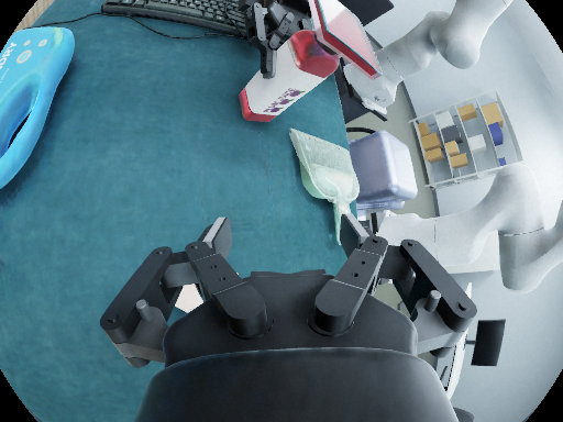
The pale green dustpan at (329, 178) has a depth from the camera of 369mm.
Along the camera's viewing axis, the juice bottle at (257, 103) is 289mm out.
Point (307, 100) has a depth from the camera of 429mm.
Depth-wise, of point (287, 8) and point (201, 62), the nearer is point (287, 8).
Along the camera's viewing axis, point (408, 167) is 644mm out.
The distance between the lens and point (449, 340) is 55mm.
